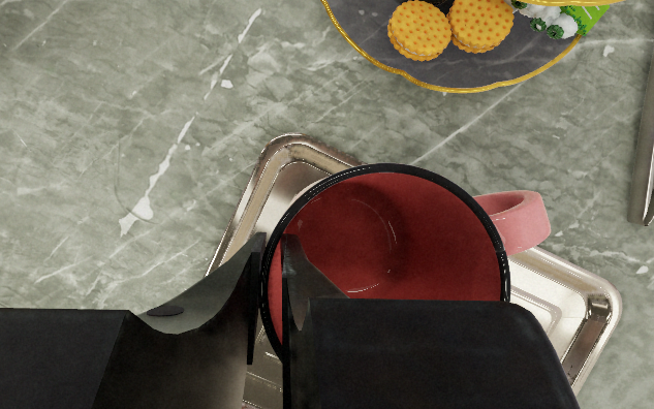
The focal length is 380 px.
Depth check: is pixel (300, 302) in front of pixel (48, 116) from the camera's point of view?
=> yes
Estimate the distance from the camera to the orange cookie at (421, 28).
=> around 28.6 cm
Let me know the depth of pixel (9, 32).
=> around 27.8 cm
